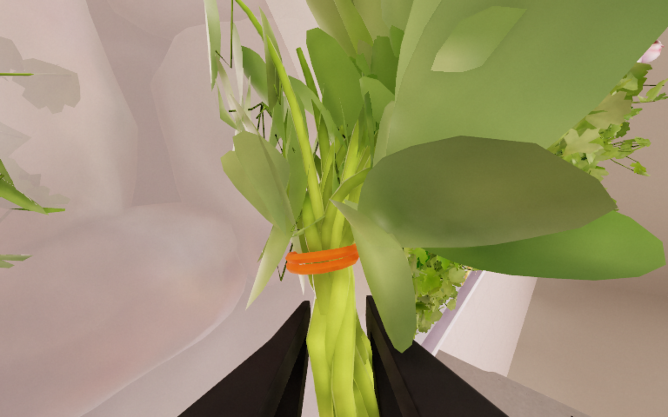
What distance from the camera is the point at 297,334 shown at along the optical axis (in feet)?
0.249

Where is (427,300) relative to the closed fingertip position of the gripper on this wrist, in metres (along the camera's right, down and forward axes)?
(0.089, 0.042, 0.112)

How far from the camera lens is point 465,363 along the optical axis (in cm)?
53.7

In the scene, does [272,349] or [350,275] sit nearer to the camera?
[272,349]

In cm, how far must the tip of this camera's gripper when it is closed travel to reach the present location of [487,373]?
62.1

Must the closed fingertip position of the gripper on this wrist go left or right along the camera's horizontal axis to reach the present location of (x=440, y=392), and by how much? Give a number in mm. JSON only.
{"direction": "right", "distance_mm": 20}

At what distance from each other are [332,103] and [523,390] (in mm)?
676

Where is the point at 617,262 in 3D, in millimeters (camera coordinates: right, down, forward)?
(66, 13, 52)

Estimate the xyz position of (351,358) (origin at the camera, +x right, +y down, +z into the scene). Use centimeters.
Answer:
(0.6, 5.1, 7.5)

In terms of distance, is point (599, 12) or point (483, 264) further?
point (483, 264)

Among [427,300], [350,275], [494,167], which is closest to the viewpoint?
[494,167]

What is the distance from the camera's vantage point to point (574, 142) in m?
0.171

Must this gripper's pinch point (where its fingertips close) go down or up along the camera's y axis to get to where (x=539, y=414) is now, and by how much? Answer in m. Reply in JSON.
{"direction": "down", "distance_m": 0.337}

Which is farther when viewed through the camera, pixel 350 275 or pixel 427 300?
pixel 427 300

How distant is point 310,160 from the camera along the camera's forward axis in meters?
0.088

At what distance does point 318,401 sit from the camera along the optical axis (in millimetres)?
71

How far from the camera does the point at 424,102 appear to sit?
1.97 inches

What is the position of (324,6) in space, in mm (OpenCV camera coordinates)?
(-4, -81, 89)

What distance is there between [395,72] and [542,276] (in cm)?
7.4

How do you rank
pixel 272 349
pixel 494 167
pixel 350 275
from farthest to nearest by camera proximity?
pixel 350 275 → pixel 272 349 → pixel 494 167

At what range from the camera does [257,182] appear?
0.250 feet

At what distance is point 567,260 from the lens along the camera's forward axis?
0.184 ft

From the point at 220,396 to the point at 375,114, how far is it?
8.8 centimetres

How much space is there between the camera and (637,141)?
23.8 cm

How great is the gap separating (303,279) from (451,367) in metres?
0.637

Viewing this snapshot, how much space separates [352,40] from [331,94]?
2.3 cm

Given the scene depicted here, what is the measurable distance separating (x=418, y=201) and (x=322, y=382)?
0.219 feet
